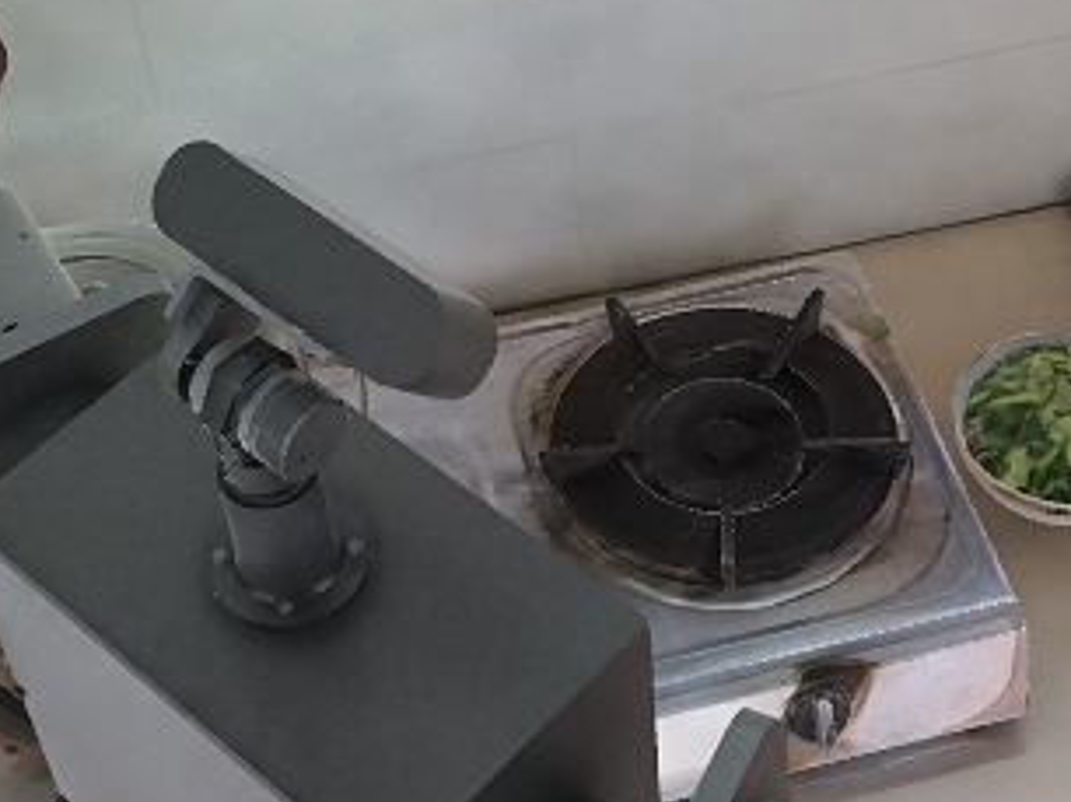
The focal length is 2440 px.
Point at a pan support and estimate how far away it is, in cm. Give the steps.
Location: (582, 401)
Edges: (546, 445), (899, 433)
Apparent span = sqrt((899 - 546)**2 + (445 - 433)**2) = 353 px
Physical span ~ 24.2 cm
Depth = focal length * physical span / apparent span = 2440 * 24.2 / 353 = 167.3 cm
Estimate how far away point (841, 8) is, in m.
1.776
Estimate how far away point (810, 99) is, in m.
1.836
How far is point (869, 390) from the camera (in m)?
1.704
